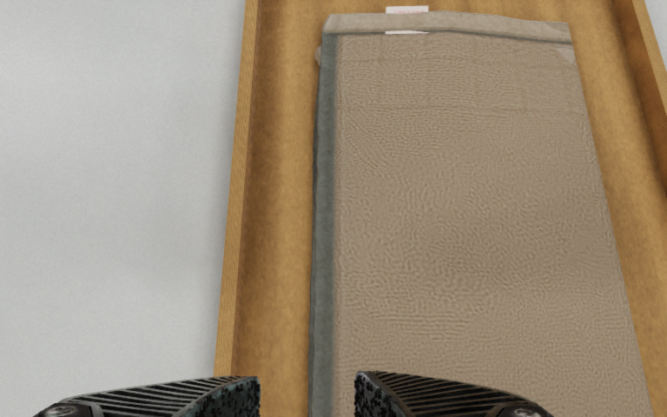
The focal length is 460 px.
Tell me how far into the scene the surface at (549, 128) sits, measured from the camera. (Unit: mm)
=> 274 mm
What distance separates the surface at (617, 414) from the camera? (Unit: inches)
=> 8.6 in
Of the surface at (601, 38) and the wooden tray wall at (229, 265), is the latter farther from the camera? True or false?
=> false
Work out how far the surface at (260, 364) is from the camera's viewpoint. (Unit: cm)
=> 23.4 cm
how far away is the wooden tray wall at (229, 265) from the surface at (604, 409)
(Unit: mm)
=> 196 mm
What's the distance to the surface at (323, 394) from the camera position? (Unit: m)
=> 0.220 m
